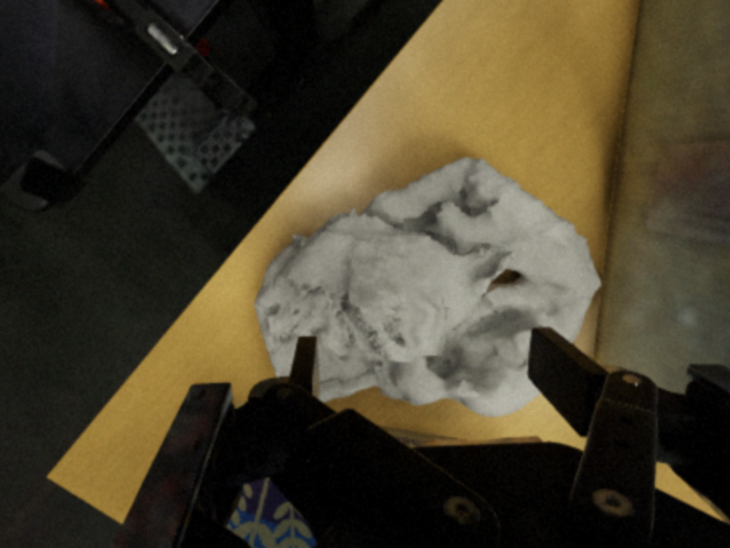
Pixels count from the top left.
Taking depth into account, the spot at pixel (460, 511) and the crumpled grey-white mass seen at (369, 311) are 0.174 m apart.
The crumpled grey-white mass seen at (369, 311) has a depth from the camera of 0.242 m.
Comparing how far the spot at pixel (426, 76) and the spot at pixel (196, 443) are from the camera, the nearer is the spot at pixel (196, 443).
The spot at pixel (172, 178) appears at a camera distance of 0.994 m.
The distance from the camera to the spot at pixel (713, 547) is 0.071 m.
